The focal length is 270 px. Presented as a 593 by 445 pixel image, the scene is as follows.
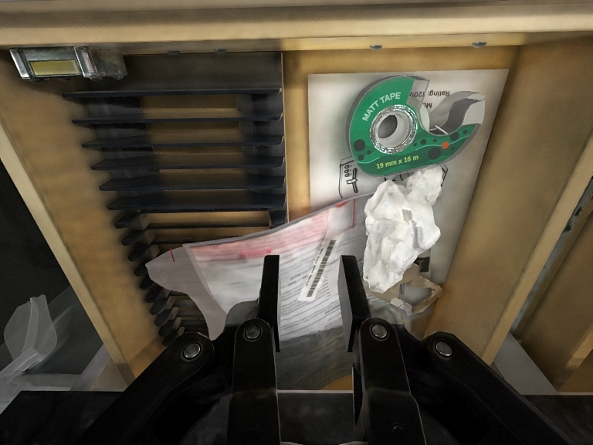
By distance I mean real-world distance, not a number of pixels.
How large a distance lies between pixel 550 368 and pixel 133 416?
0.352 m

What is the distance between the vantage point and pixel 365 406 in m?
0.070

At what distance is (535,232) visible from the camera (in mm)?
183

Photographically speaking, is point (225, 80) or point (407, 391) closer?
point (407, 391)

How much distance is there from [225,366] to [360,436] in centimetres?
4.3

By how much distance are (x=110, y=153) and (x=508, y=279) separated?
0.331 meters

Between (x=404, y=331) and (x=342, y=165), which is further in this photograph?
(x=342, y=165)

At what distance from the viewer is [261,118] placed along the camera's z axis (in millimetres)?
186

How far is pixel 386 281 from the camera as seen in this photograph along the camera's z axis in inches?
9.59

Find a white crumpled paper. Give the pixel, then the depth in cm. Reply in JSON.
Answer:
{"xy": [393, 253], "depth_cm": 22.4}

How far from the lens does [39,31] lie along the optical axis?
0.127m

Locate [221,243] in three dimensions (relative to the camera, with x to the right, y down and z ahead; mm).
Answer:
(-62, 18, 223)

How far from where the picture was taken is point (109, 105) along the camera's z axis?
8.03 inches

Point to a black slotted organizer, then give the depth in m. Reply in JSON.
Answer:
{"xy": [198, 191], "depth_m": 0.245}

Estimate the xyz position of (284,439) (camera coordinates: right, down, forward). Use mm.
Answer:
(-8, 149, 184)

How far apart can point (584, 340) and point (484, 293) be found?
8.5cm

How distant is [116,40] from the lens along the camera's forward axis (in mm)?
129

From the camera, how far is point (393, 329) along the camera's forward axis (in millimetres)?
88

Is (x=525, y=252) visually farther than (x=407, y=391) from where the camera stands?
Yes
